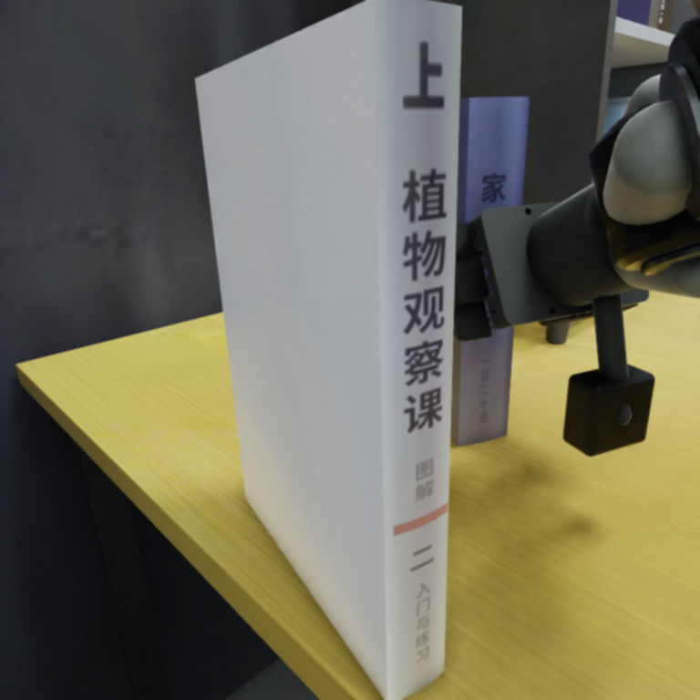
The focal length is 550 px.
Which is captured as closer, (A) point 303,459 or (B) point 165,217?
(A) point 303,459

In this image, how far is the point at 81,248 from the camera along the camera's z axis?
0.665 m

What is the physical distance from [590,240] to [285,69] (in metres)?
0.158

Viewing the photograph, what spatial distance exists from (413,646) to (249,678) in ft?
3.137

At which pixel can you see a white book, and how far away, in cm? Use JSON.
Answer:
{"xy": [377, 118], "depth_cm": 15.4}

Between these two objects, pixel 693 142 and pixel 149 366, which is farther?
pixel 149 366

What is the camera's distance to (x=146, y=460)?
42.5cm

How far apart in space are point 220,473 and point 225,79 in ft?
0.872

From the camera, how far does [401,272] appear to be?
0.562ft

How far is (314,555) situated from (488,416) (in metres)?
0.202

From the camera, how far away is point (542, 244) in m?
0.290

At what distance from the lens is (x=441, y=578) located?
0.739 ft

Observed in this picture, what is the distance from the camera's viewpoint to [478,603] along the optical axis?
281mm

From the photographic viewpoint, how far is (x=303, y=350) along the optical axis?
0.233 metres

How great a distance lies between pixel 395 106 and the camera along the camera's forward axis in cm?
15.5

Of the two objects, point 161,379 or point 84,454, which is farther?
point 84,454

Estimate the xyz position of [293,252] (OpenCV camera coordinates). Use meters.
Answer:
(-0.023, -0.039, 0.222)

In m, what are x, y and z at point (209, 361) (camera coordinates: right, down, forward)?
(-0.159, 0.013, 0.623)
